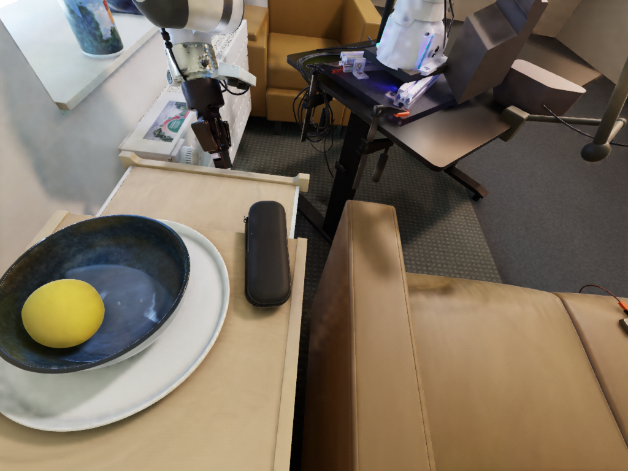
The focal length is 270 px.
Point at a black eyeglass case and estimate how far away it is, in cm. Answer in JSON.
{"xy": [266, 292], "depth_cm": 35.9}
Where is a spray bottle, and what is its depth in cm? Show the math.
Position in the image: (92, 21)
Endpoints: (74, 34), (112, 15)
Size in the image = √((112 − 74)² + (34 − 15)²) = 42 px
Physical size ≈ 8.9 cm
Depth = focal length × physical size ÷ size in the image = 270 × 8.9 ÷ 42 = 57.2 cm
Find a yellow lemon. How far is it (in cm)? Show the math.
Position in the image: (73, 305)
Endpoints: (48, 283), (78, 344)
Size in the image = √((78 − 48)² + (344 − 283)²) = 68 px
Physical size ≈ 7.2 cm
Depth = focal length × physical size ÷ size in the image = 270 × 7.2 ÷ 68 = 28.6 cm
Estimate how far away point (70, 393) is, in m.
0.29
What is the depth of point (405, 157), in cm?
188.2
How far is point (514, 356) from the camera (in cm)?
68.1
